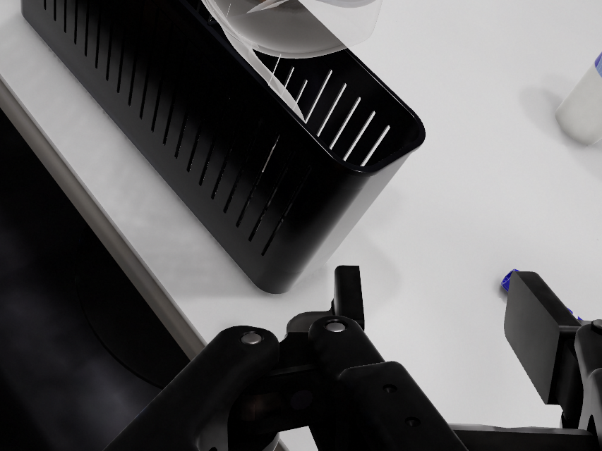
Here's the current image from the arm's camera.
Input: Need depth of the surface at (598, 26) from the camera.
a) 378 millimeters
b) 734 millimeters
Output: b)
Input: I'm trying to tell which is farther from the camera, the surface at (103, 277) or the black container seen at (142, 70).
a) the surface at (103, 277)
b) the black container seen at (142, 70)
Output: a)
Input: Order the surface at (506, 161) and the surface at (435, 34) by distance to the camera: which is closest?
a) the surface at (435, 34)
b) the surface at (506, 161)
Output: b)
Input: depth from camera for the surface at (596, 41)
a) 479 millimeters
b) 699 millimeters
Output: b)
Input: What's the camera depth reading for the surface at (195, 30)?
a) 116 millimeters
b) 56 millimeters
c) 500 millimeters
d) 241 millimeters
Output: d)
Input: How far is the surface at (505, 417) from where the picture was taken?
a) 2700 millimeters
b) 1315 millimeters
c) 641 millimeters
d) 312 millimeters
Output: d)
